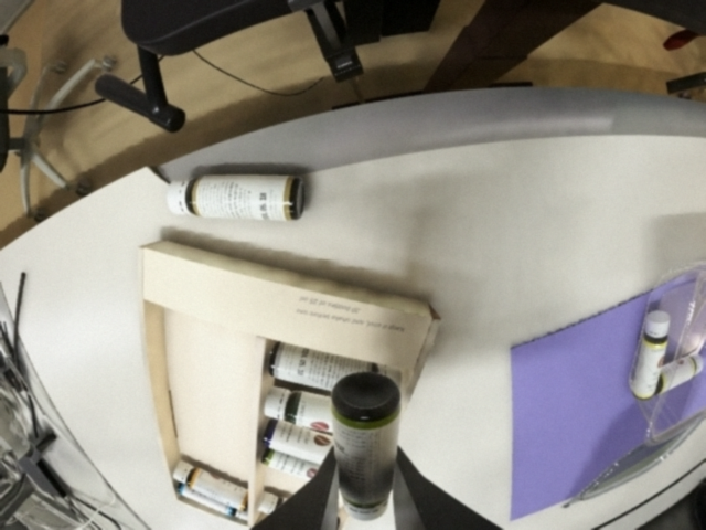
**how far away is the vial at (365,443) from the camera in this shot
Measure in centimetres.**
9.1 centimetres

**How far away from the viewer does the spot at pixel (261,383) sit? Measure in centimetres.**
18.3 centimetres

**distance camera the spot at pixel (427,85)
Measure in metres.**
0.654 metres

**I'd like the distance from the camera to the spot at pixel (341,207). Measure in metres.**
0.175 metres

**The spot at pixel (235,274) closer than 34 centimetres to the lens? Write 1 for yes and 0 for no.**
1

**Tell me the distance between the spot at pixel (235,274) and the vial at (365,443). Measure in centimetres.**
11.1 centimetres

